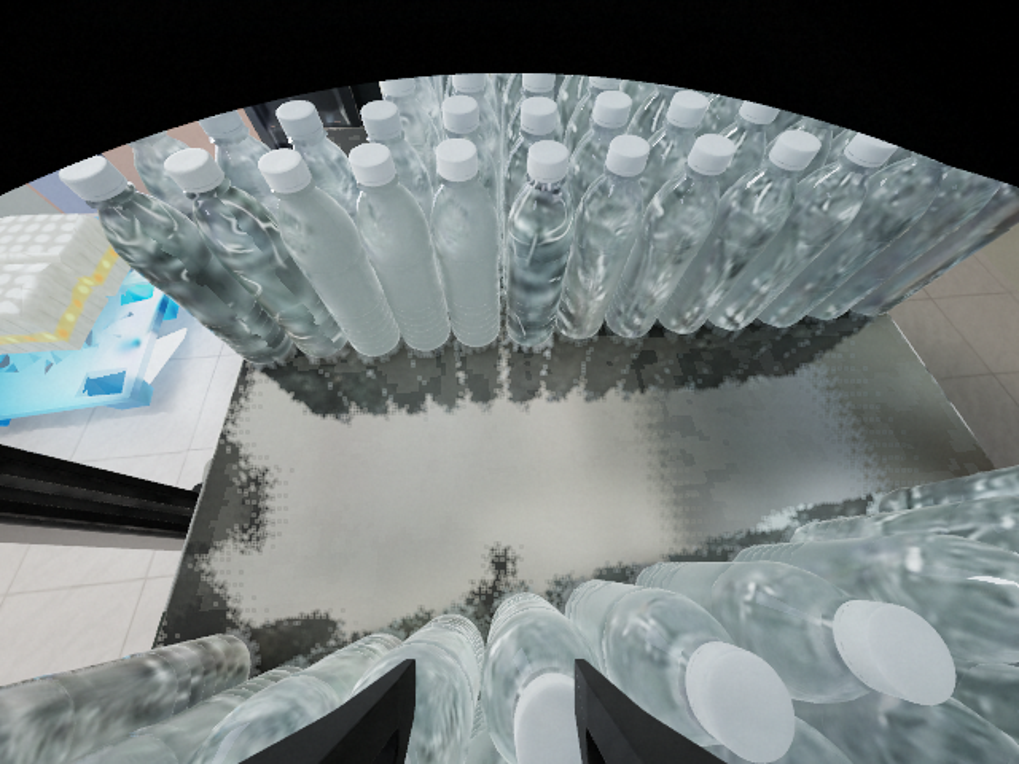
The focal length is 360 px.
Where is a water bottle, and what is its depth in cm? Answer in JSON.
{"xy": [478, 229], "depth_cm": 27.8}
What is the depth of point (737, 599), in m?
0.173
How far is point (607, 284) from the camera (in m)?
0.341
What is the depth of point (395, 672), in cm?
8.6
